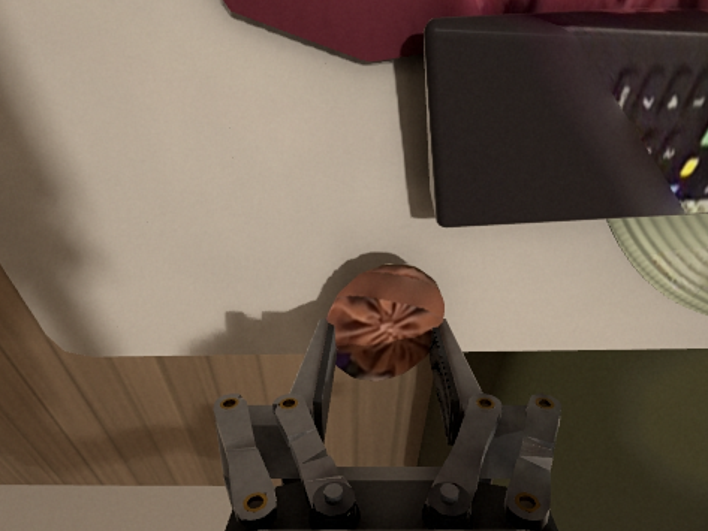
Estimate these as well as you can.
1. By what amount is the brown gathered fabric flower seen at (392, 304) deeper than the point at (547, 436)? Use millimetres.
72 mm
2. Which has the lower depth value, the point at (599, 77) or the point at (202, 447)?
The point at (599, 77)
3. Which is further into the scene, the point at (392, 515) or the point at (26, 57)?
The point at (26, 57)
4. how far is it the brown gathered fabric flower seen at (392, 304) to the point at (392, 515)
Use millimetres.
102 mm
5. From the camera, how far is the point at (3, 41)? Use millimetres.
175 mm
